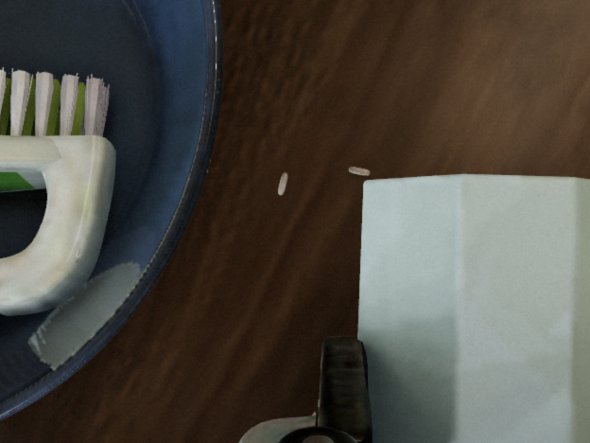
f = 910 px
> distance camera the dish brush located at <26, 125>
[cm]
24.7 centimetres.
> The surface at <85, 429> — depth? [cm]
26.9 centimetres.
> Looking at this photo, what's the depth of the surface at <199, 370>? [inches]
10.4 inches.
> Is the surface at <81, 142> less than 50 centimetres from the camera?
Yes.
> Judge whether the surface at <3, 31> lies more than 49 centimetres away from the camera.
No.
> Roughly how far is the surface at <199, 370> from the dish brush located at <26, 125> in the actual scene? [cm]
8.4 centimetres.
